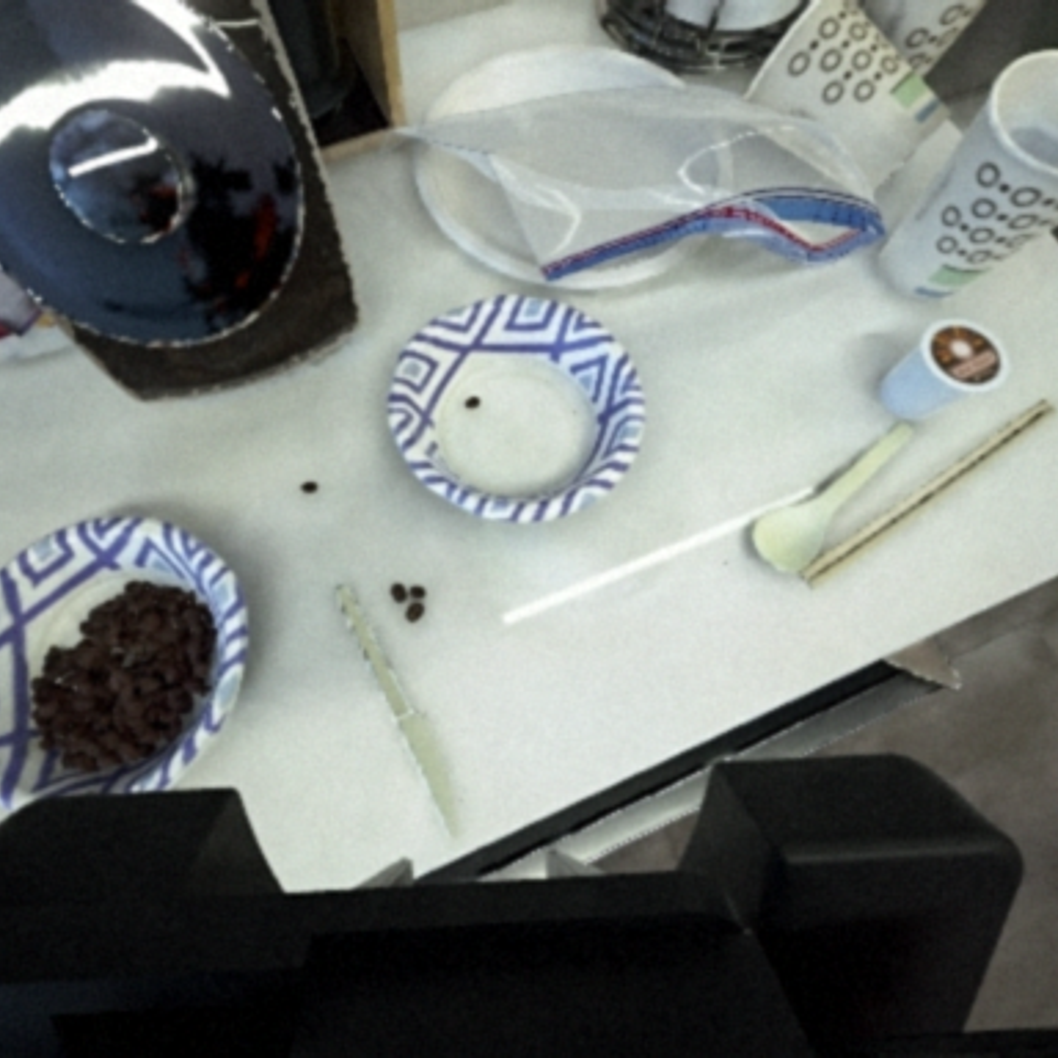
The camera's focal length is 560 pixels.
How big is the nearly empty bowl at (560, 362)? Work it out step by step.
Actual span ≈ 14.9 cm
Edges: (389, 409), (644, 409)
Span in pixels = 644 − 389 = 255 px
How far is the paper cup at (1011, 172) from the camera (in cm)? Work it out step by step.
Actual span ≈ 7.8 cm
Edges: (975, 115), (1049, 230)
Span in pixels = √((1049 − 975)² + (230 − 115)²) = 137 px
Distance = focal length × actual span / span in pixels = 560 × 7.8 / 137 = 31.9 cm
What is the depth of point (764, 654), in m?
0.322
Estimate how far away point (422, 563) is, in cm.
33.6
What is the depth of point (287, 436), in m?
0.360
